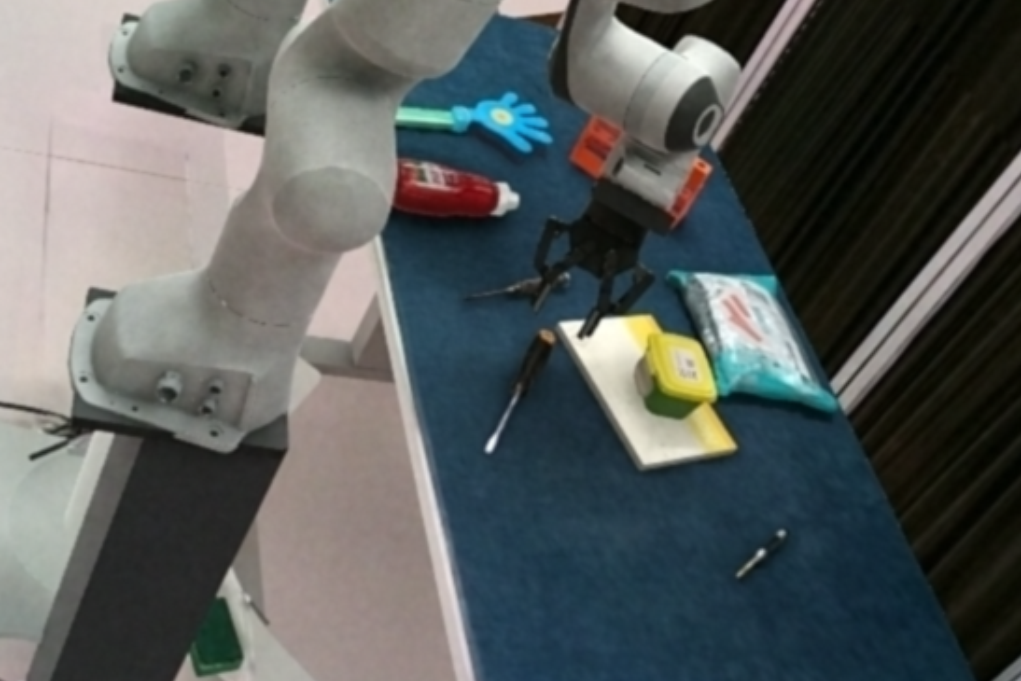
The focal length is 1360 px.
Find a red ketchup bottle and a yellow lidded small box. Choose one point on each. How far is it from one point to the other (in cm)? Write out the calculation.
Red ketchup bottle: at (463, 198), depth ≈ 169.2 cm
Yellow lidded small box: at (672, 374), depth ≈ 154.8 cm
Offset in the image plane ≈ 31.3 cm
Depth offset = 169.2 - 154.8 = 14.4 cm
Total distance = √(offset in the image plane² + depth offset²) = √(31.3² + 14.4²) = 34.5 cm
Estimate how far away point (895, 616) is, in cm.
149.7
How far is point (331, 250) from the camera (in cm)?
110.0
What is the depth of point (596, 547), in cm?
140.1
